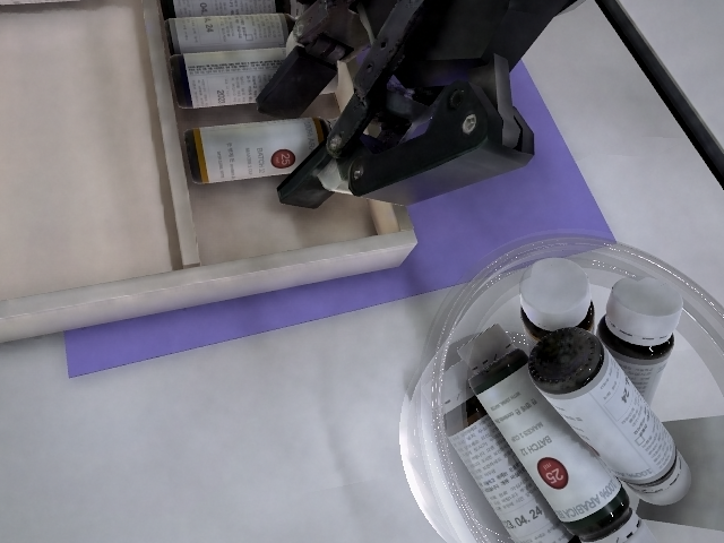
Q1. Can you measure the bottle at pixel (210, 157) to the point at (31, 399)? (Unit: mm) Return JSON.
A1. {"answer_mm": 116}

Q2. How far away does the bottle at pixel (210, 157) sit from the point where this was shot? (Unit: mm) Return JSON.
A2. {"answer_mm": 216}

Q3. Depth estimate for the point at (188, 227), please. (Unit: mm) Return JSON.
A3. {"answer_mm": 198}

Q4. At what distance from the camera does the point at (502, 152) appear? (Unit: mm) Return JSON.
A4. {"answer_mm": 148}

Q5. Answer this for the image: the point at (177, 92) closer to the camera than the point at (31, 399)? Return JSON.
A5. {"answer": false}

